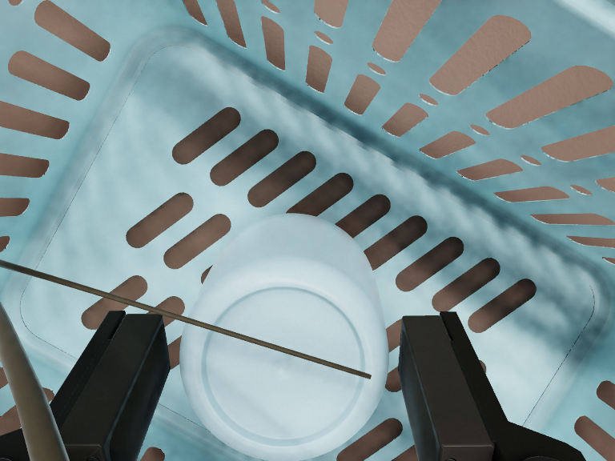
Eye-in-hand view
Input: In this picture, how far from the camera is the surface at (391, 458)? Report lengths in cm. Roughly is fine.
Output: 22 cm
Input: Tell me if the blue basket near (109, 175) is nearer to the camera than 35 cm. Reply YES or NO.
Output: YES
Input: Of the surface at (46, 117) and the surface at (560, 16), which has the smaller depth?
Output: the surface at (560, 16)
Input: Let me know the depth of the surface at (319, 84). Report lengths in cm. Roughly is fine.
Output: 21 cm
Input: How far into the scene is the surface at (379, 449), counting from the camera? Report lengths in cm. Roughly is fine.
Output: 22 cm
